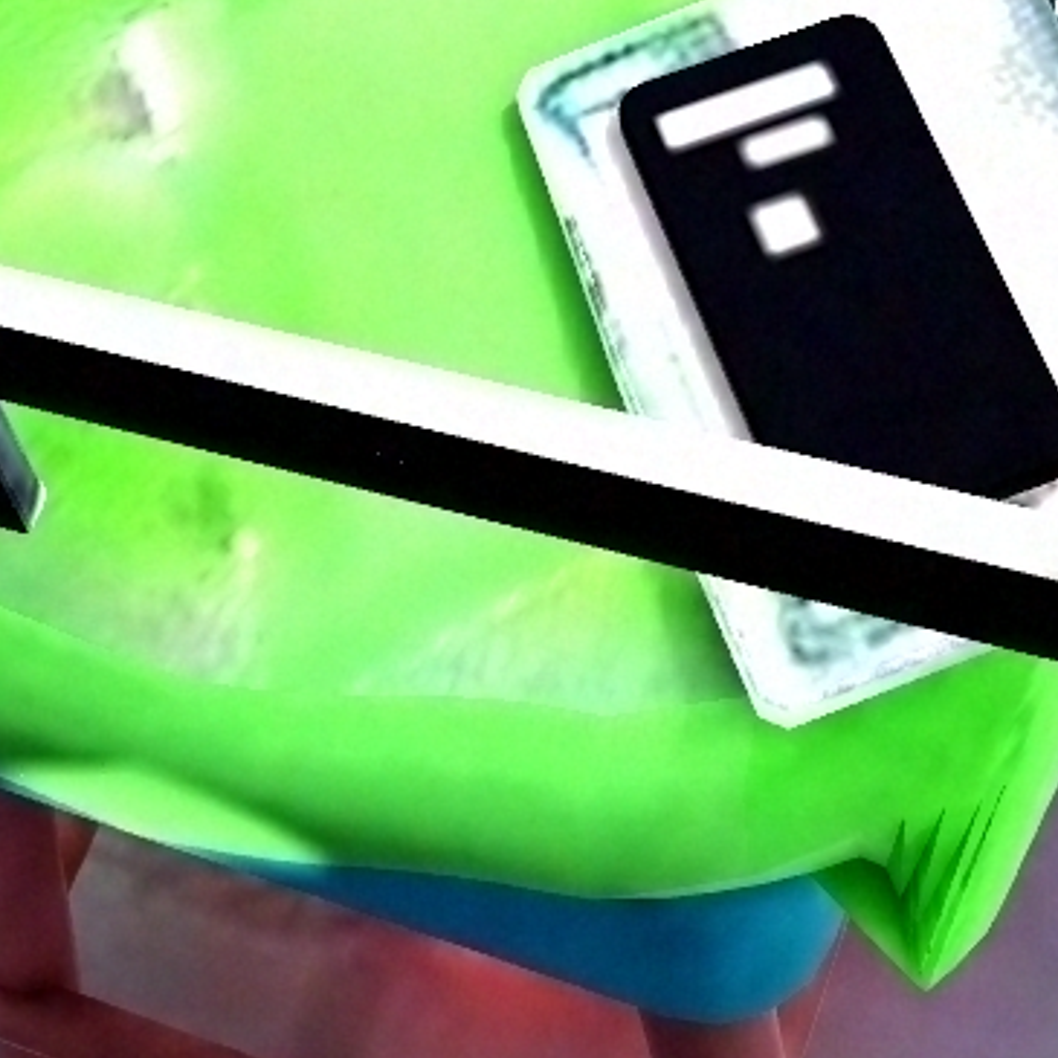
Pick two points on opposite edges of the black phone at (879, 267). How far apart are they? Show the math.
Physical span ≈ 7.9 cm
Edge pixels: (710, 340), (977, 226)
Apparent span = √((977 - 710)² + (340 - 226)²) = 290 px
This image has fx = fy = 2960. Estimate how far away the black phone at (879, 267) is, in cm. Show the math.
Depth = focal length · physical span / apparent span = 2960 · 7.9 / 290 = 80.6 cm
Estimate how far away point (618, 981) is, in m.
0.98
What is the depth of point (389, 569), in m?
0.80
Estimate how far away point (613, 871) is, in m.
0.81
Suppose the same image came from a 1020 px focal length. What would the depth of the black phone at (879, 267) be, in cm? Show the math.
Depth = focal length · physical span / apparent span = 1020 · 7.9 / 290 = 27.8 cm
